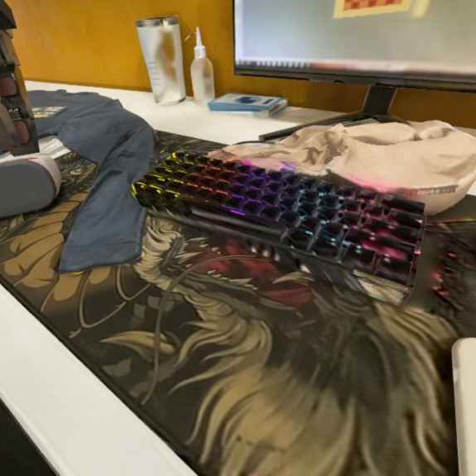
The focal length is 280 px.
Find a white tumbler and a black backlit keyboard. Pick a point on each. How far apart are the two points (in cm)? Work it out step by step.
White tumbler: pixel (156, 43), depth ≈ 58.2 cm
Black backlit keyboard: pixel (323, 245), depth ≈ 21.8 cm
Gap across the image ≈ 46.4 cm
Depth gap = 58.2 − 21.8 = 36.4 cm
Straight-line distance = √(gap across the image² + depth gap²) = √(46.4² + 36.4²) = 59.0 cm
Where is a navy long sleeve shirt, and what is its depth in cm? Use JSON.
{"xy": [83, 124], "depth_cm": 58.1}
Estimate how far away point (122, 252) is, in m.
0.268
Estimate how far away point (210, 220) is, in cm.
27.2
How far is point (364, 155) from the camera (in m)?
0.281
